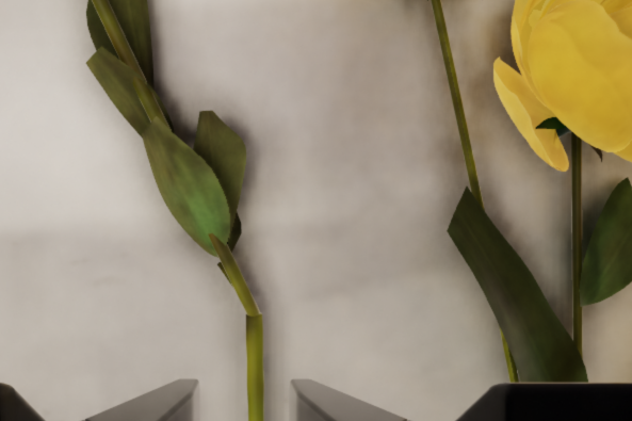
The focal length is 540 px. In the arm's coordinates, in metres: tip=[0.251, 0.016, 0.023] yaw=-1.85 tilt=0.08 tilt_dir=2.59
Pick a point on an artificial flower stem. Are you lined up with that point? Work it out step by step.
Artificial flower stem: pixel (219, 172)
Spot straight below the gripper: (246, 349)
Gap right in the image ≈ -0.007 m
Gap up in the image ≈ 0.045 m
Image right, in the arm's axes = (cos(yaw), sin(yaw)) = (cos(-1.85), sin(-1.85)) = (-0.276, -0.961)
Image up, in the arm's axes = (-sin(yaw), cos(yaw)) = (0.961, -0.276)
Move = gap right × image right + gap up × image up = -0.007 × (-0.276, -0.961) + 0.045 × (0.961, -0.276) = (0.045, -0.006) m
Goal = tip + move = (0.251, 0.016) + (0.045, -0.006) = (0.296, 0.010) m
Length of the move = √(0.045² + (-0.006)²) = 0.045 m
Lined up (within 0.02 m)? 0.045 ≥ 0.02, so no
